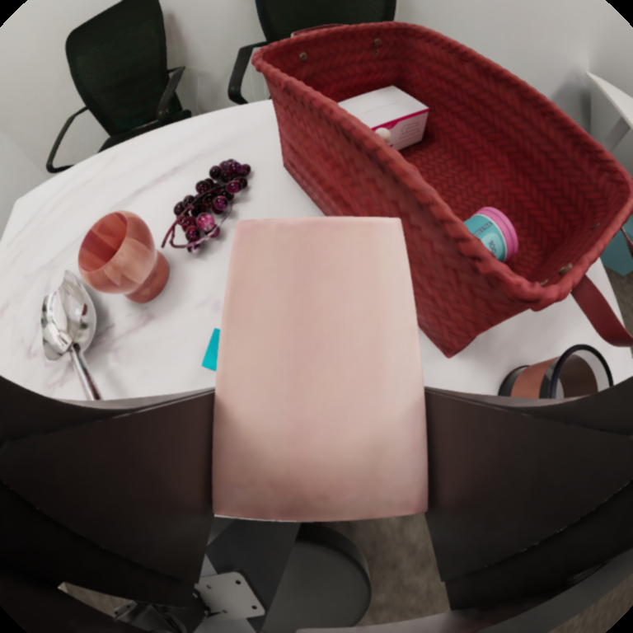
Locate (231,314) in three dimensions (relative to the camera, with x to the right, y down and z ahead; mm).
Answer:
(-26, -1, 88)

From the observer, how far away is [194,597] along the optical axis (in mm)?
206

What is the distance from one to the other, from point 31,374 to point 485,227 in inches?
26.23

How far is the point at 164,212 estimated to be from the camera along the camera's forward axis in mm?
377

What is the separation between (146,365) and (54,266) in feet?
1.008

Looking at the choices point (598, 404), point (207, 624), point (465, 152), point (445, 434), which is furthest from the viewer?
point (465, 152)

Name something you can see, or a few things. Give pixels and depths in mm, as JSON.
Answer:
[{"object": "dark purple grapes", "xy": [199, 203], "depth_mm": 351}, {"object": "light pink box", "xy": [327, 433], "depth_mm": 75}, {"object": "reddish-pink cup", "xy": [120, 270], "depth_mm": 250}, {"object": "metal scoop", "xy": [68, 342], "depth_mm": 315}]

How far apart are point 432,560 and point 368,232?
3.920 feet

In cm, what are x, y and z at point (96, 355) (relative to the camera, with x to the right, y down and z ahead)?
(-29.4, 5.2, 31.6)

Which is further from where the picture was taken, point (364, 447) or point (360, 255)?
point (360, 255)

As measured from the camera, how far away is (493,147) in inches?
11.69

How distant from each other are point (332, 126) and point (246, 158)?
244 millimetres

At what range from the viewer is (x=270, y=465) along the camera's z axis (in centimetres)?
7.2

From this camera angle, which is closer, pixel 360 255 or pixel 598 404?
pixel 598 404

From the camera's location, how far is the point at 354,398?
0.079 metres

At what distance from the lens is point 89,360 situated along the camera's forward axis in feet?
1.032

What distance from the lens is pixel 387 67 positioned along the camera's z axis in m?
0.316

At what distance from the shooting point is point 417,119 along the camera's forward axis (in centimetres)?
33.3
